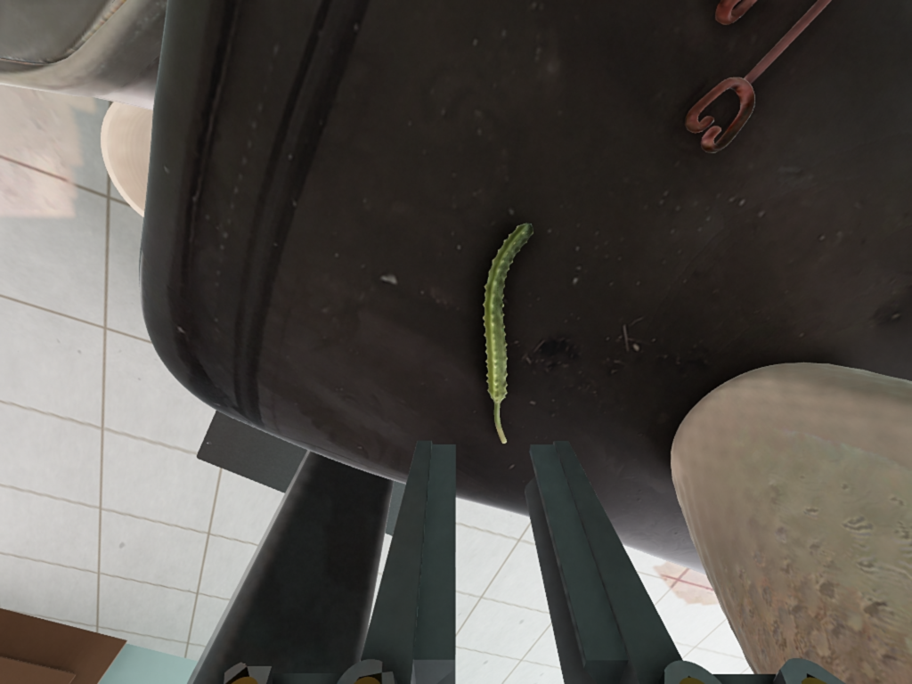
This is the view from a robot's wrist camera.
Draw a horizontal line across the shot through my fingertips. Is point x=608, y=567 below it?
Yes.
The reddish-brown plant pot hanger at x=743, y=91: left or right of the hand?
Right, I think.
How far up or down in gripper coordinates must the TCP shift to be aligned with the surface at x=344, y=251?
In the gripper's frame, the vertical correction needed to align with the surface at x=344, y=251 is 5.4 cm up.
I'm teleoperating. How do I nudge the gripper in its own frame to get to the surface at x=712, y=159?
Move 9.9 cm right, 9.1 cm up and 9.0 cm forward.
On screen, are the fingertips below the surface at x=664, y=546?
No.
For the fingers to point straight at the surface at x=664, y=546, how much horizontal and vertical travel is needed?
Just 14.6 cm right and 17.1 cm down.
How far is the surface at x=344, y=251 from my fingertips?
Roughly 11.1 cm.
